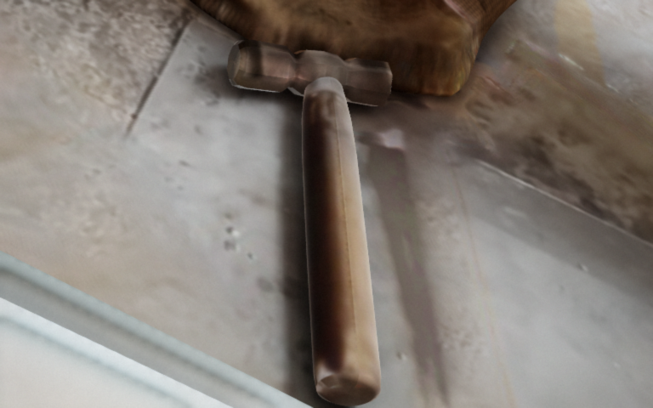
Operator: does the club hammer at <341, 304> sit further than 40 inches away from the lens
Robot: Nope.
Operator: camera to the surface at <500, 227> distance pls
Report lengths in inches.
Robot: 33.4 inches.
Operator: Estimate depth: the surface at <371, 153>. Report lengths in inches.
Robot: 33.3 inches.
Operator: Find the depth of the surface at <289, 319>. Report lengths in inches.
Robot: 28.7 inches.
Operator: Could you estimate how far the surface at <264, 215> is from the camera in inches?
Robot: 30.4 inches.
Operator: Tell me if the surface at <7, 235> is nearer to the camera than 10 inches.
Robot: Nope.
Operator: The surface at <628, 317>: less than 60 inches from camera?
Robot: Yep.
